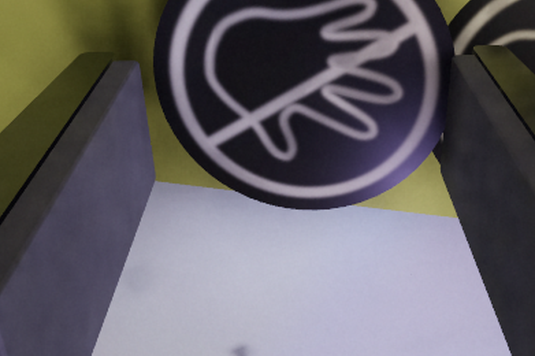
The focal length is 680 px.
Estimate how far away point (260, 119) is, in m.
0.09
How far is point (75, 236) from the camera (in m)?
0.06
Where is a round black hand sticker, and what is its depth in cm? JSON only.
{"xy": [361, 85], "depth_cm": 8.9}
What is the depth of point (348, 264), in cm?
12.5
